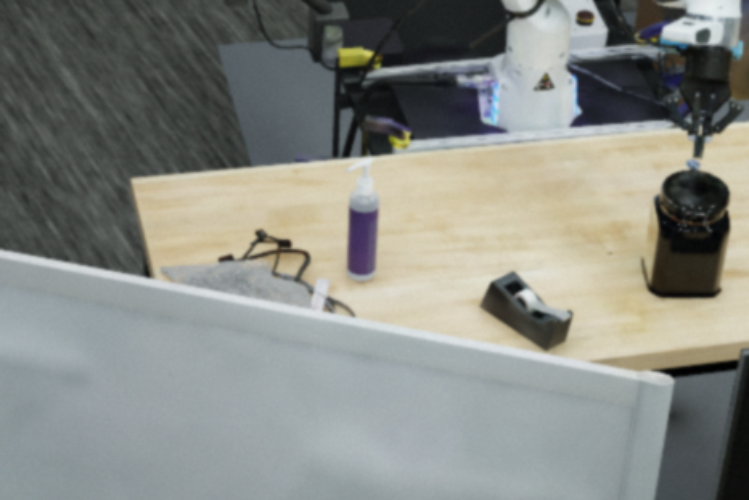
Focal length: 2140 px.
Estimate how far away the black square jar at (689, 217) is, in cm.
339.6
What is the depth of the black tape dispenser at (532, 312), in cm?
332.4
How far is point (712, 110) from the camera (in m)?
3.39
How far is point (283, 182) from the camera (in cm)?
356.8
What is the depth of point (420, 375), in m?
2.66
